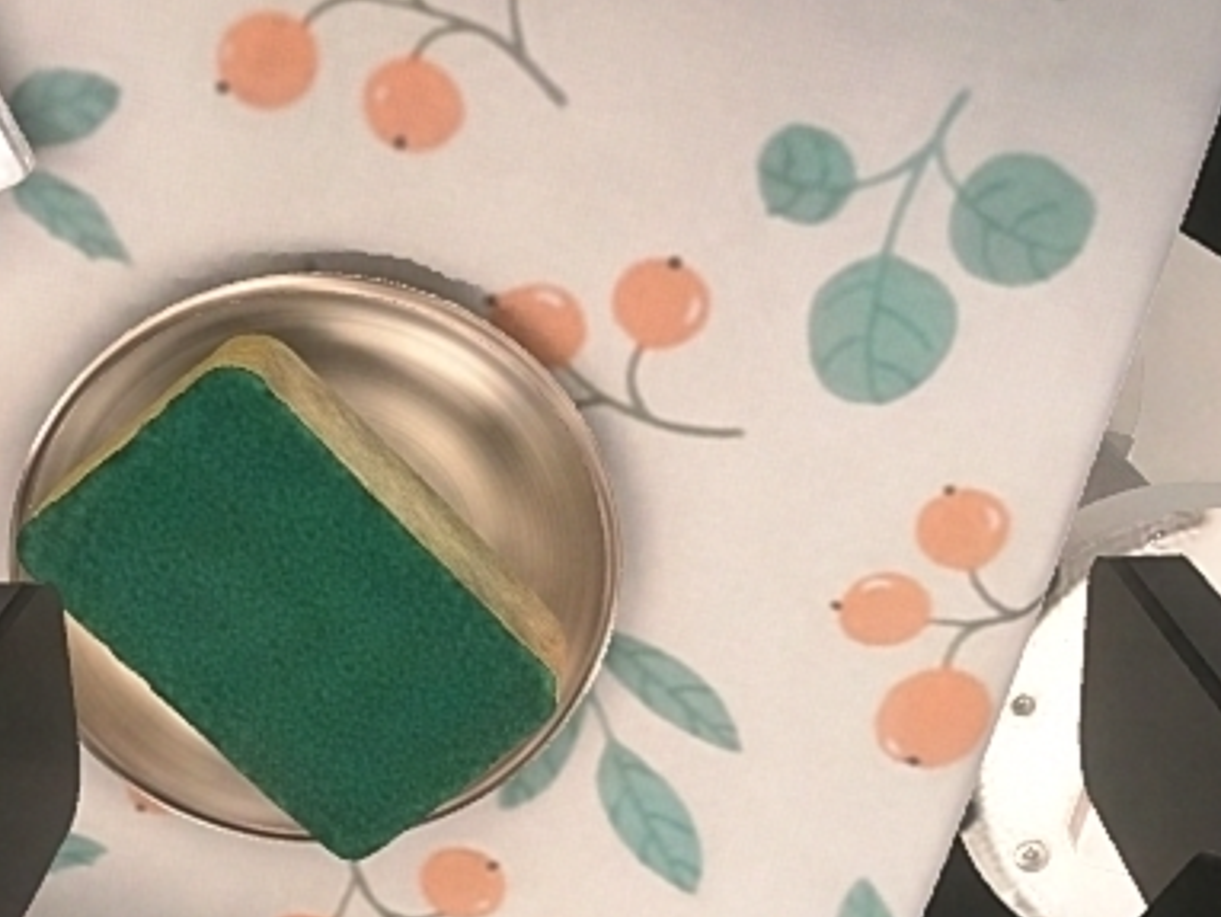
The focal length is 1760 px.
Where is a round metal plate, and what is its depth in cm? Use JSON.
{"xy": [385, 356], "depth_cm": 39.0}
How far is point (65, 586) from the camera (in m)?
0.373
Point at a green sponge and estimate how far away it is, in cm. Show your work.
Pixel: (356, 643)
Opposite edges: (124, 425), (479, 779)
Span in the image = sqrt((479 - 124)**2 + (779 - 425)**2) = 501 px
Real span ~ 10.9 cm
Depth = focal length * real span / span in the image = 1760 * 10.9 / 501 = 38.3 cm
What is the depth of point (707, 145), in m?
0.383
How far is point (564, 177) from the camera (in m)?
0.384
